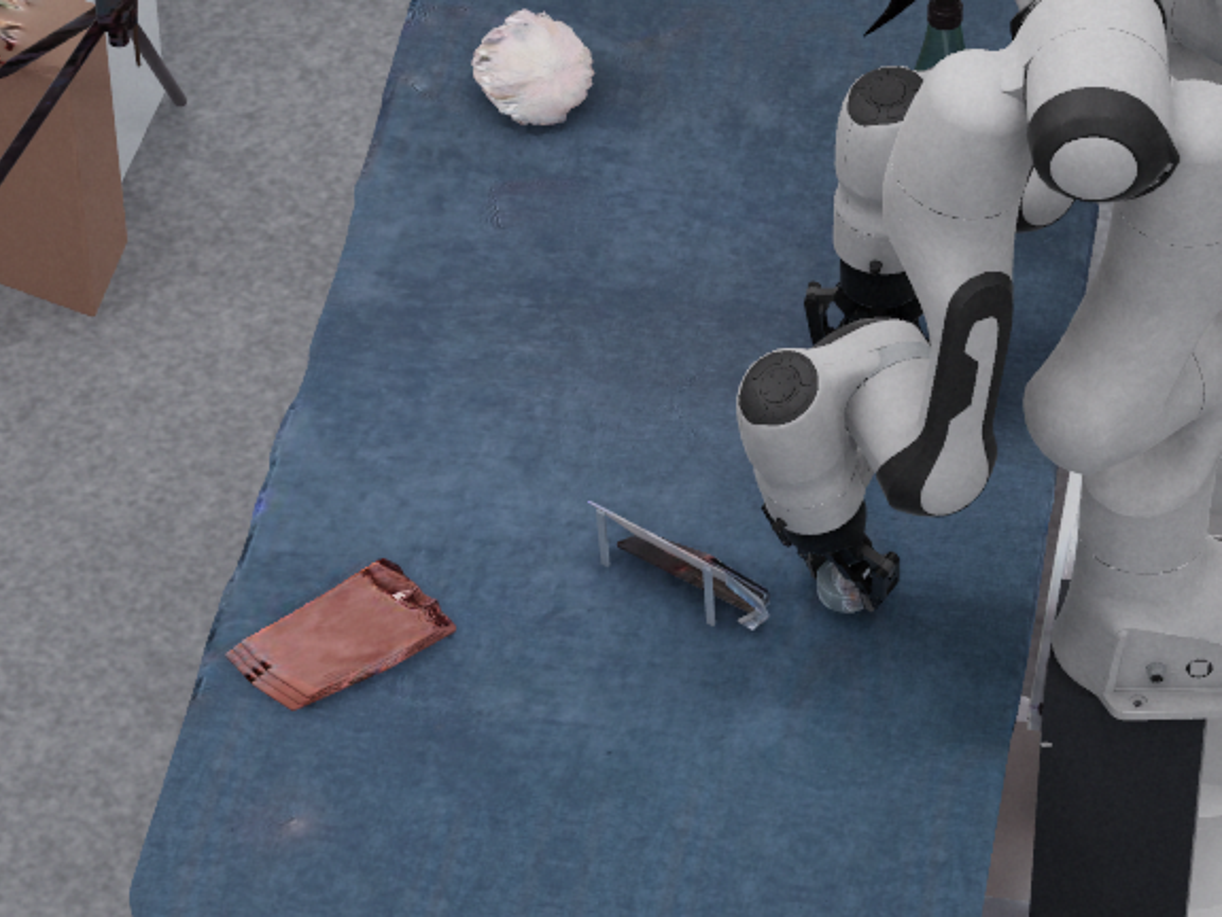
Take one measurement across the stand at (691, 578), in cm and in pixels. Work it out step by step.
True span ≈ 17.0 cm
Edge pixels: (598, 527), (765, 620)
Apparent span = √((765 - 598)² + (620 - 527)²) = 191 px
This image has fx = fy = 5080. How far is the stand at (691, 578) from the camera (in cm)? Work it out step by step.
Distance = focal length × true span / apparent span = 5080 × 17.0 / 191 = 452.1 cm
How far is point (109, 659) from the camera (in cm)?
551.9
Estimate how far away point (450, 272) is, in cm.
483.7
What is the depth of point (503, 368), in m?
4.739
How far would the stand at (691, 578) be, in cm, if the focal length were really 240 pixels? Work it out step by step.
Distance = focal length × true span / apparent span = 240 × 17.0 / 191 = 21.4 cm
